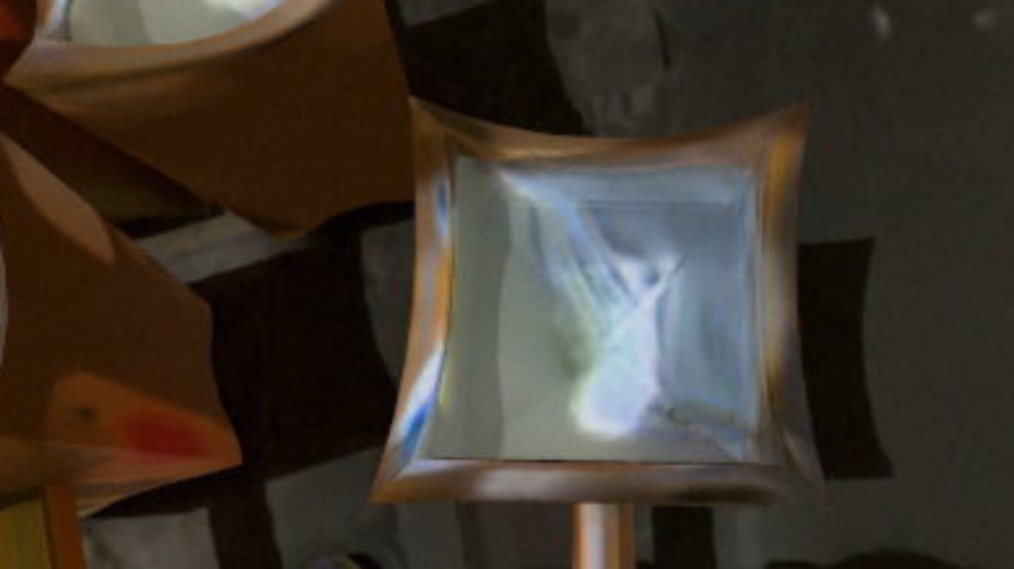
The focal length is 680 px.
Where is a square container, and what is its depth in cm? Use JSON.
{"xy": [661, 315], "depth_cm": 18.9}
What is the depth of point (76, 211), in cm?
20.5
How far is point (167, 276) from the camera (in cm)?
25.3
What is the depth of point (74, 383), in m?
0.177
